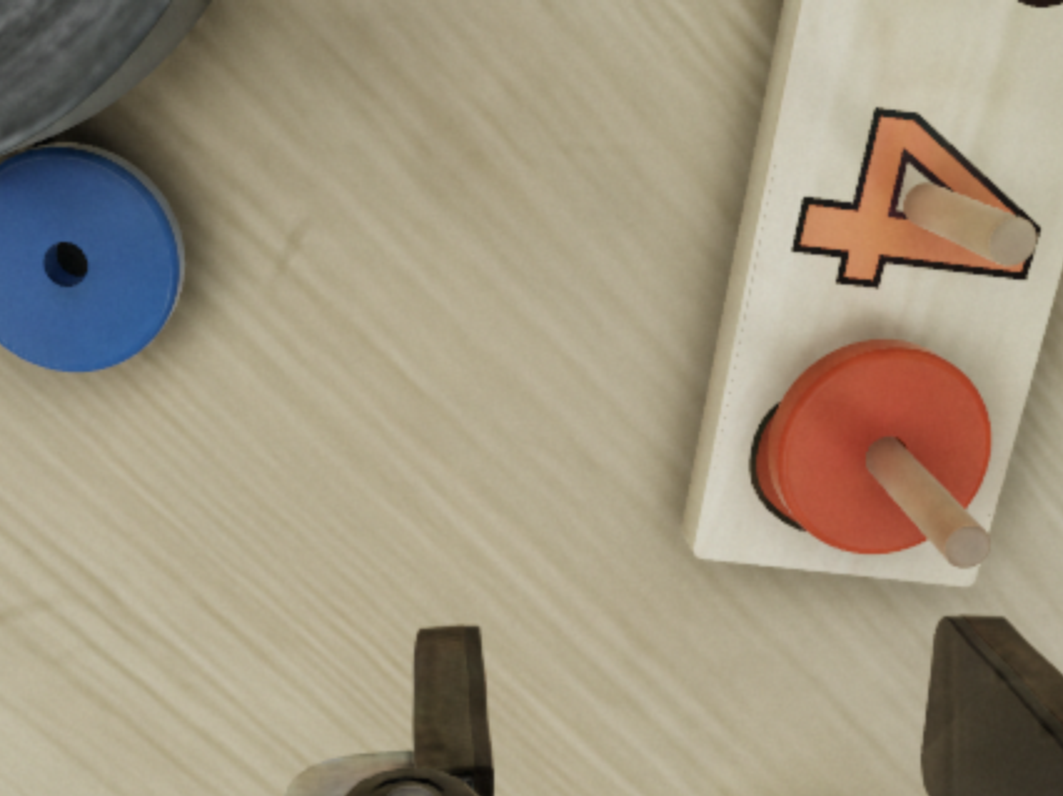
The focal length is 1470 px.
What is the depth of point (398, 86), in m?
0.249
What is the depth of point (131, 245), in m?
0.247
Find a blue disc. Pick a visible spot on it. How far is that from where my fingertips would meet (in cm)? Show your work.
Where the fingertips would meet: at (696, 687), depth ≈ 17.1 cm
Blue disc: at (98, 303), depth ≈ 25.1 cm
Forward = object depth - fingertip depth = 25.1 - 17.1 = 8.0 cm
Right of the fingertips ≈ -8.7 cm
Down from the fingertips ≈ -6.1 cm
Straight-line distance = √(forward² + right² + down²) = √(8.0² + (-8.7)² + (-6.1)²) = 13.3 cm
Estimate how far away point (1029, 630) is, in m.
0.290
